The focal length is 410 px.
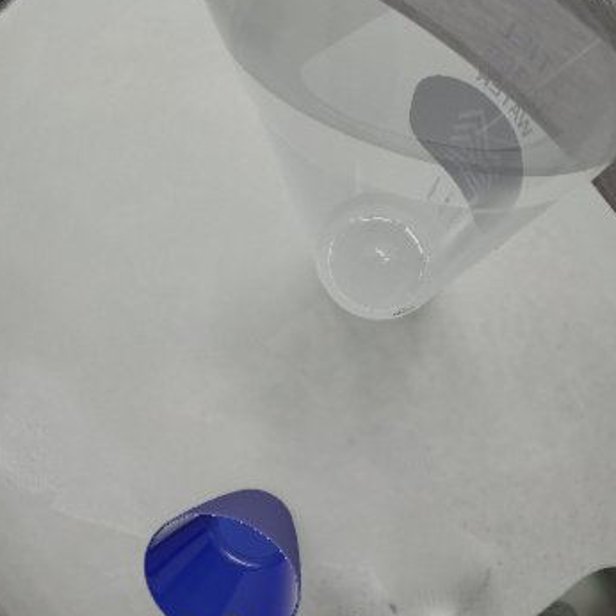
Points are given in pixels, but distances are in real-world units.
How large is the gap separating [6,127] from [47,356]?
23.6 cm

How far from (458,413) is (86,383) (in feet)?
0.810

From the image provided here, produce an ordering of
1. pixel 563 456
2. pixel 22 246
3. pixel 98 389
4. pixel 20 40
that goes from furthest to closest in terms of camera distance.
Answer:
1. pixel 20 40
2. pixel 22 246
3. pixel 98 389
4. pixel 563 456

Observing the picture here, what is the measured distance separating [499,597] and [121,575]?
27.2 cm

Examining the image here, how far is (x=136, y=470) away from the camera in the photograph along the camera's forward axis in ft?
0.803

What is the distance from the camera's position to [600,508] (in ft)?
0.689

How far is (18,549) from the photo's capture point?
0.247 m

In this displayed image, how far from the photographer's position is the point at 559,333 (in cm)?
22.8

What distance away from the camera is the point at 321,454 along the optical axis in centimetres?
23.5

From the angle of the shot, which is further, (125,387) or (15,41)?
(15,41)

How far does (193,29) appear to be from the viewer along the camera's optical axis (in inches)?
11.15

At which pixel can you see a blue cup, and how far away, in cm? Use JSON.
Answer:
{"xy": [241, 565], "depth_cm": 21.9}

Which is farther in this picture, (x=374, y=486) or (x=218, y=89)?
(x=218, y=89)

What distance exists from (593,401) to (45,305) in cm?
39.2

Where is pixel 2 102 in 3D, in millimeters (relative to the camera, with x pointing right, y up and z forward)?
(-303, 219, 302)

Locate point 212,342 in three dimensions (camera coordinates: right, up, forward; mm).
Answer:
(-59, -21, 249)

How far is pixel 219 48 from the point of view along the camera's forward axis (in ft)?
0.909

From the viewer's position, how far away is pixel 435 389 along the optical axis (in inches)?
9.17
